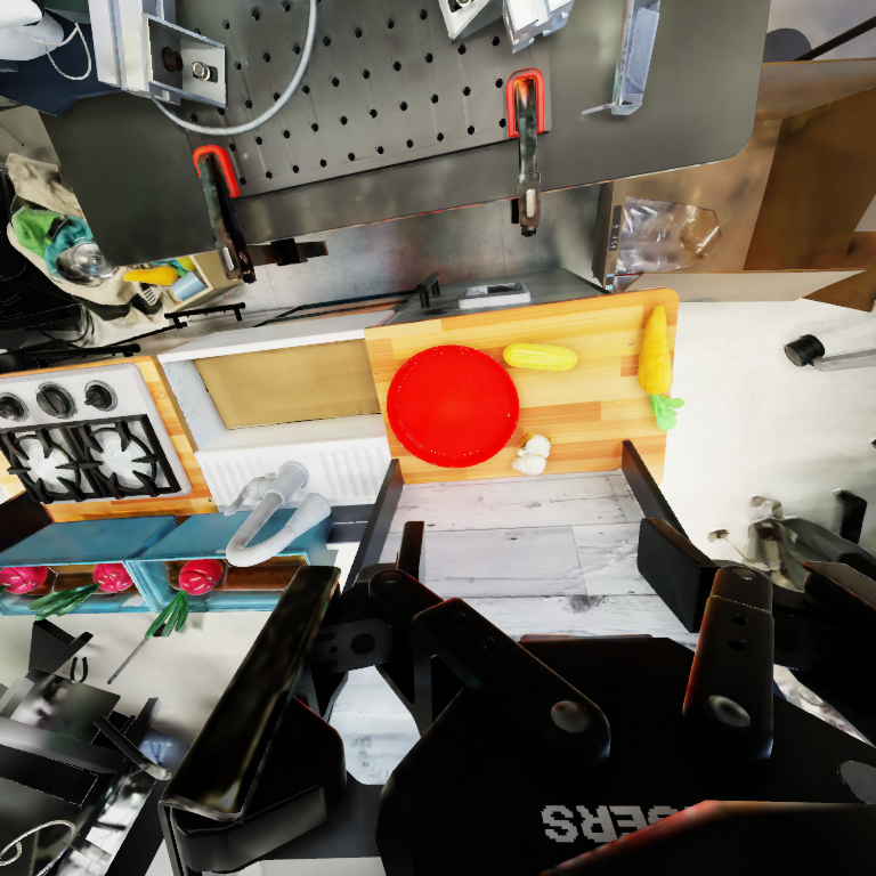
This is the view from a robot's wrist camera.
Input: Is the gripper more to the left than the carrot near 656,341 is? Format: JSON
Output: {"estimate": true}
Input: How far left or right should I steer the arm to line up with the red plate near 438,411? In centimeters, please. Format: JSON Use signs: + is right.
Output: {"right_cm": -4.1}
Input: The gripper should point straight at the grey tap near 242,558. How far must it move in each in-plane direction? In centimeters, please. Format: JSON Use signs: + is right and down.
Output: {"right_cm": -25.9, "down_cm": 16.7}
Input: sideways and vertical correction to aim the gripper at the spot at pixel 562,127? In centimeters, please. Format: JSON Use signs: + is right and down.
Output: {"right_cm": 6.3, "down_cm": -24.1}
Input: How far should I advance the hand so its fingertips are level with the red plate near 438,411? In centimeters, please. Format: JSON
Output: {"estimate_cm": 43.9}
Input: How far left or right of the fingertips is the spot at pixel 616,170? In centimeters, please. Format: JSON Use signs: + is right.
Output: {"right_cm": 11.0}
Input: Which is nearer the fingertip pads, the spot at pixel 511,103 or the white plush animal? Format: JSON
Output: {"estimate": "spot at pixel 511,103"}
